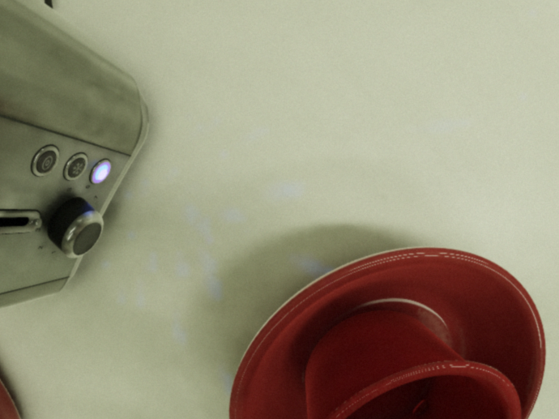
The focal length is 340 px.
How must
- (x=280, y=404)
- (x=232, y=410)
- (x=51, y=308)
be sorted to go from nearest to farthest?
1. (x=232, y=410)
2. (x=280, y=404)
3. (x=51, y=308)

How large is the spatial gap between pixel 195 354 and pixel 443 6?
273 mm

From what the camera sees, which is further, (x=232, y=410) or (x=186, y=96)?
(x=186, y=96)

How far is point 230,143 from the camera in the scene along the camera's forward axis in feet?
0.602

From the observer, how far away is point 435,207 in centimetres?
18.1

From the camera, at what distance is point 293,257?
18.5 centimetres

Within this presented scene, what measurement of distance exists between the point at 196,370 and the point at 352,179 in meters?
0.149

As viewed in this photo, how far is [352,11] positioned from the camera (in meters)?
0.178

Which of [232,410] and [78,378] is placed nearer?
[232,410]

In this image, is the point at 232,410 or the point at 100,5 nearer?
the point at 232,410

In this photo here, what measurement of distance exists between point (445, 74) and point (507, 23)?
7.7 centimetres

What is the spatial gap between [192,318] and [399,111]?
6.74 inches

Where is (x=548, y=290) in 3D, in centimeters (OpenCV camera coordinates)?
(18.9, 5.8, 17.9)

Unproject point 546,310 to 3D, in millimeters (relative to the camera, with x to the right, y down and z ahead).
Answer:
(190, 73, 180)

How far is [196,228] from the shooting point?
18.6 centimetres

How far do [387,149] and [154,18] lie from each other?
0.549 ft

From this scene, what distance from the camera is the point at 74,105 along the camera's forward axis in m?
0.108

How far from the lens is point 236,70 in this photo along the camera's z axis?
18.2 centimetres

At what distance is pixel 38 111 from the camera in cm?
9.1

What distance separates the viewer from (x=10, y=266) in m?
0.114

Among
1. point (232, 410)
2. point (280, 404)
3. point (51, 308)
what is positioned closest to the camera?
point (232, 410)

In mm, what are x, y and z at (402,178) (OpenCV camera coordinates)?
(69, -17, 181)

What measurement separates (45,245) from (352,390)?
0.147 m
